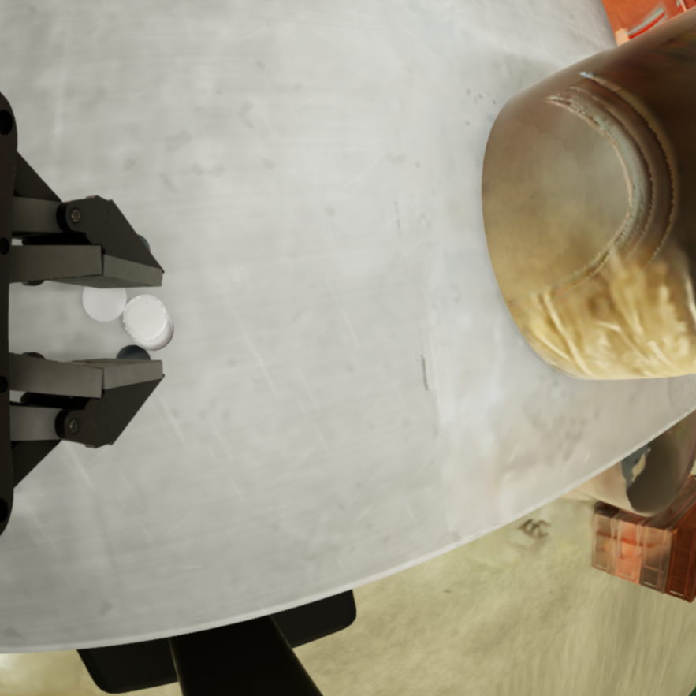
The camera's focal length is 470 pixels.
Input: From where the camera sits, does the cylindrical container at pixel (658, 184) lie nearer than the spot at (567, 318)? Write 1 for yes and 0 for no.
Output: 1
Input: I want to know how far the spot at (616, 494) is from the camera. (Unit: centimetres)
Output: 113 cm
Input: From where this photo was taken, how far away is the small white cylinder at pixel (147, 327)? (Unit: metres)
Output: 0.19 m
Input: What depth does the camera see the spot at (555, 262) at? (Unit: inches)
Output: 9 in
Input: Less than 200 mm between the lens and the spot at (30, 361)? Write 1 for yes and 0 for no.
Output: 1
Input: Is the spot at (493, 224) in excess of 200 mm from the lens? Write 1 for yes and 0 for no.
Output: 1
